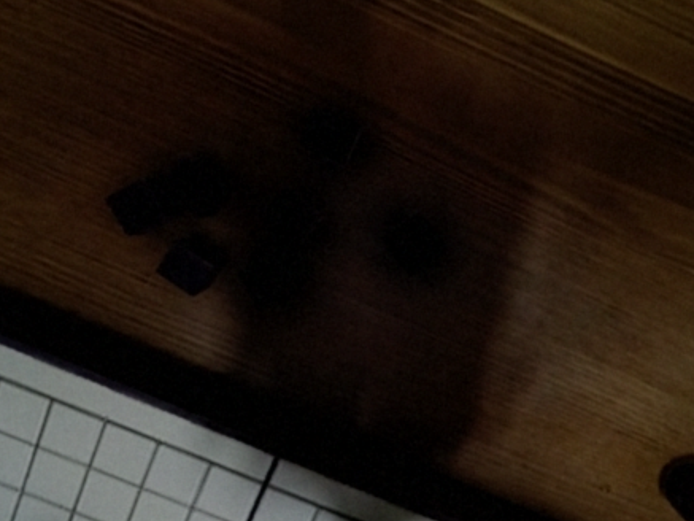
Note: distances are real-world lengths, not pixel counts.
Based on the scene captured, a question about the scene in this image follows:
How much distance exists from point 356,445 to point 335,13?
115mm

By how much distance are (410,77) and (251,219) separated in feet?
0.181

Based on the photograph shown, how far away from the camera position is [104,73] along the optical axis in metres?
0.096

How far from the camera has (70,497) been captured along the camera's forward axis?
0.098 metres

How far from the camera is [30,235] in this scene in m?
0.104

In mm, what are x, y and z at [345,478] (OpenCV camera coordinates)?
(0, 54, 93)

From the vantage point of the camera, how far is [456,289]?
3.91 inches

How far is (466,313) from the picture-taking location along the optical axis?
0.329 feet

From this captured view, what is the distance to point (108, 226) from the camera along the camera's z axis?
0.335ft

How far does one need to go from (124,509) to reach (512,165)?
0.438 feet

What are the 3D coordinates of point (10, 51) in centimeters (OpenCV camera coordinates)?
(-8.5, -5.4, 9.6)

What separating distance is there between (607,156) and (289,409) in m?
0.110

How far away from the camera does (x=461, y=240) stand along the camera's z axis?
0.097 metres

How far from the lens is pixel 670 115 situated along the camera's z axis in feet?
0.292

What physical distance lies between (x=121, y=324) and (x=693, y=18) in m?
0.168

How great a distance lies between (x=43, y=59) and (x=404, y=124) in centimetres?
9.4

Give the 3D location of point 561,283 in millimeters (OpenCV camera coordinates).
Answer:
(59, 6, 97)

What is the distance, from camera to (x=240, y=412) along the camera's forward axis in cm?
9.9
